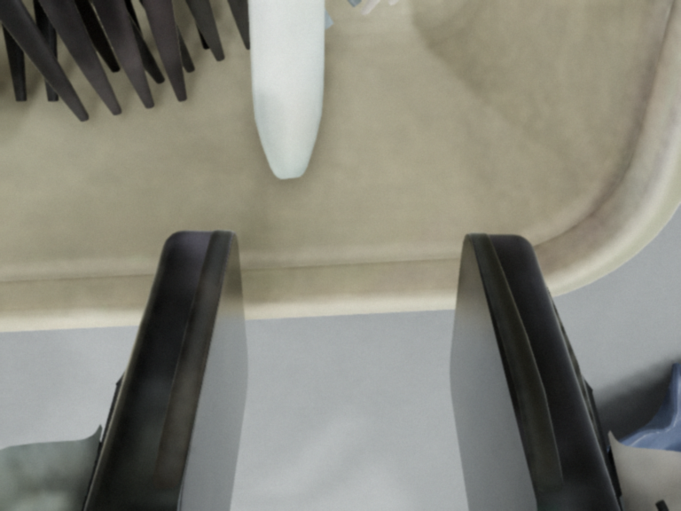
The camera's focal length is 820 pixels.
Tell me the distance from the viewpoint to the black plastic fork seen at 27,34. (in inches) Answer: It's 4.7 in away.
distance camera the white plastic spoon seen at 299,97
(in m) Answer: About 0.121 m from the camera.
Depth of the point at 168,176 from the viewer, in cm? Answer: 13.9 cm from the camera.
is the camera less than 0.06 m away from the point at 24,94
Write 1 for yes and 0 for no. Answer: 0
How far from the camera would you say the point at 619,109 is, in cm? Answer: Maybe 11.6 cm.
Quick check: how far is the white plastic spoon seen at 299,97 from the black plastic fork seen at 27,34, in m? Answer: I get 0.041 m.
